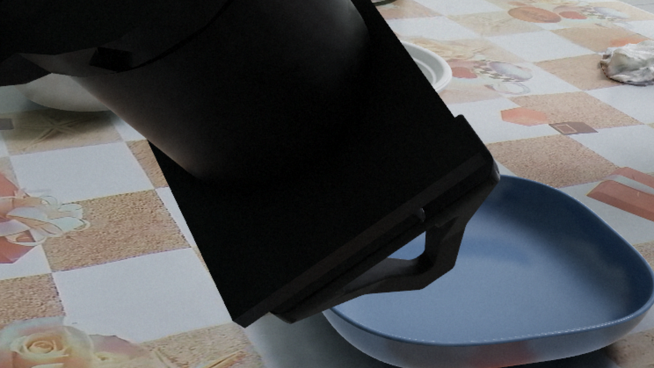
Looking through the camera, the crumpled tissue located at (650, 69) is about 71 cm away.
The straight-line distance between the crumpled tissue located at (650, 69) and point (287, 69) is 56 cm.
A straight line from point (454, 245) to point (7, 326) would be 20 cm long.
